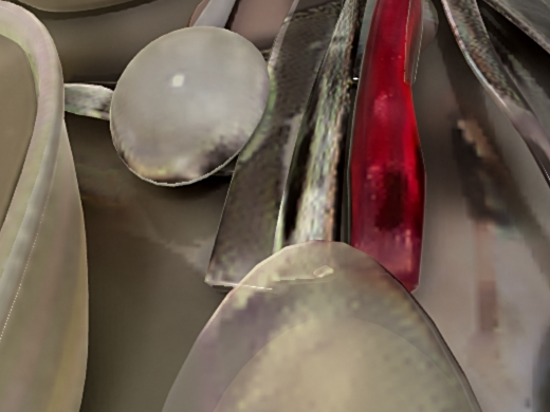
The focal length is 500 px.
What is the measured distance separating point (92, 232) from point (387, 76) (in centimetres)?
7.4

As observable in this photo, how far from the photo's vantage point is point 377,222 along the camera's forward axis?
0.272 ft

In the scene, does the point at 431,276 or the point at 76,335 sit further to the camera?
the point at 431,276

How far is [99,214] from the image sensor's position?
10.7cm

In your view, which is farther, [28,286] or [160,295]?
[160,295]

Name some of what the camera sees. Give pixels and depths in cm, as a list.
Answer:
- white spoon (172,138): 9.6 cm

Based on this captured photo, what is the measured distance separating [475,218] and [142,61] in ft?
0.269

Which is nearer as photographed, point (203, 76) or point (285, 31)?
point (203, 76)

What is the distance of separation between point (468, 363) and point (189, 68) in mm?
81

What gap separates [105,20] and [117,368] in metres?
0.128

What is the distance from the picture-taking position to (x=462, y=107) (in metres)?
0.115

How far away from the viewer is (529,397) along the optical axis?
0.230 feet

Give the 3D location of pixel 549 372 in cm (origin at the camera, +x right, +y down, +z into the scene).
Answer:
(4.5, 2.9, 7.2)

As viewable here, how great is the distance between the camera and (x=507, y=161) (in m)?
0.103

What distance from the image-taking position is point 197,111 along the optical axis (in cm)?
9.9

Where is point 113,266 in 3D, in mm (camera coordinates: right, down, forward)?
(-33, 12, 98)

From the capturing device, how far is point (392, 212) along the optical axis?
84 mm

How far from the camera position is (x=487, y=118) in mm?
112
